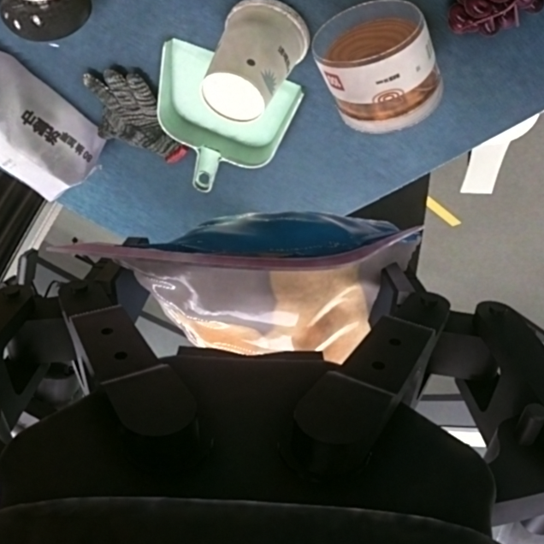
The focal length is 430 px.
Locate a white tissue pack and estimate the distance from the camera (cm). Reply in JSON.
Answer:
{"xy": [38, 147], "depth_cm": 47.0}

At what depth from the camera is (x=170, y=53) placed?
1.211 feet

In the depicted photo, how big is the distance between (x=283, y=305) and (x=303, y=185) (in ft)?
1.40

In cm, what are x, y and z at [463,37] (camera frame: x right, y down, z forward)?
(14.8, -17.3, 26.8)

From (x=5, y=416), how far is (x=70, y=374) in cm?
38.6

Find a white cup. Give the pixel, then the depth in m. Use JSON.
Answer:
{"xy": [239, 73], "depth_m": 0.267}

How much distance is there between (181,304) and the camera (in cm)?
11.2

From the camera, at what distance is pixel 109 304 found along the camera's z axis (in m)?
0.10

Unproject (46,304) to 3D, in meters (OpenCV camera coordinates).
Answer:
(-0.061, 0.010, 0.106)

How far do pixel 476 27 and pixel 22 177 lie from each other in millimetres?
569

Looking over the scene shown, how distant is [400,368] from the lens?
0.08 metres

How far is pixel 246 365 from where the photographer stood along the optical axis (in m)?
0.09

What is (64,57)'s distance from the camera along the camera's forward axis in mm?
419

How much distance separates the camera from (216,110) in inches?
12.19

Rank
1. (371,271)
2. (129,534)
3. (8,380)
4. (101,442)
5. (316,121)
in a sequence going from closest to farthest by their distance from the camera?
(129,534) → (101,442) → (8,380) → (371,271) → (316,121)

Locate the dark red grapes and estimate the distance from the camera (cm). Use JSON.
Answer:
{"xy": [485, 11], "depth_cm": 21.6}

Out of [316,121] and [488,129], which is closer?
[488,129]

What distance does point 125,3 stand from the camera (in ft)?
1.07

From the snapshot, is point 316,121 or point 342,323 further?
point 316,121

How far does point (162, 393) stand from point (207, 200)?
58.9 centimetres
